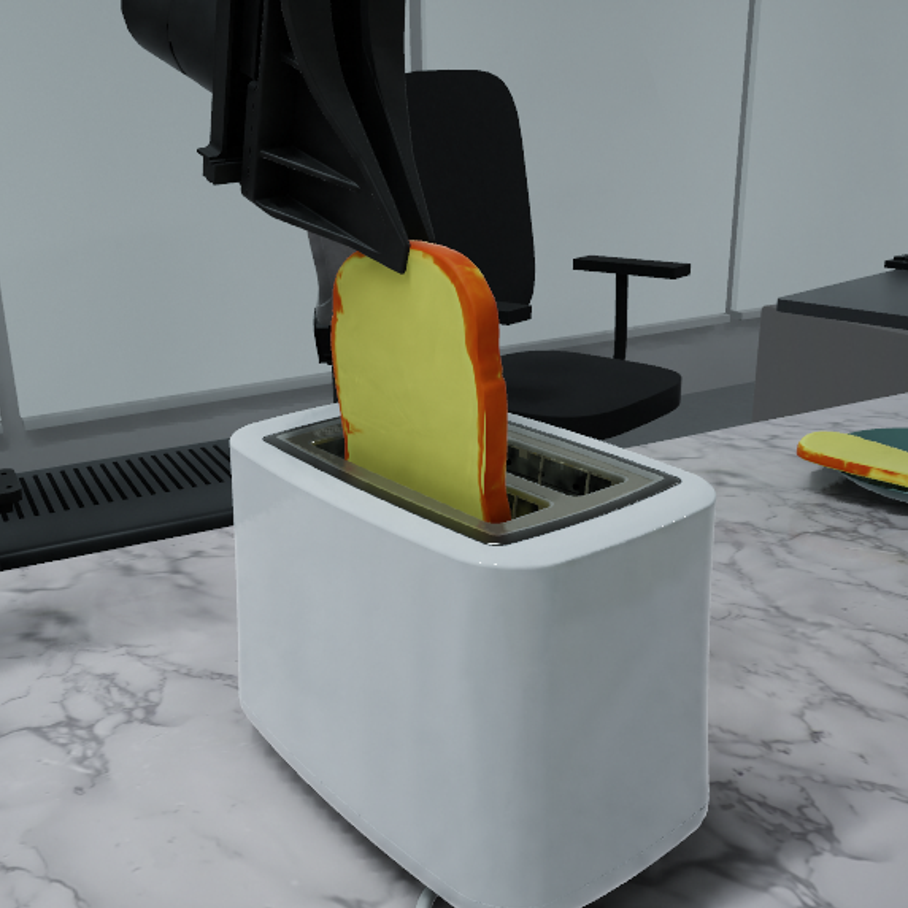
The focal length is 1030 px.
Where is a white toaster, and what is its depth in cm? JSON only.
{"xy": [461, 654], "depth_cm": 36.8}
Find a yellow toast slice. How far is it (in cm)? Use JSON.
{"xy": [905, 467], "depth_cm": 80.4}
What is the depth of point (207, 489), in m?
1.171
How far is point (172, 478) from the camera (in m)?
1.210
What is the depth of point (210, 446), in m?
1.322
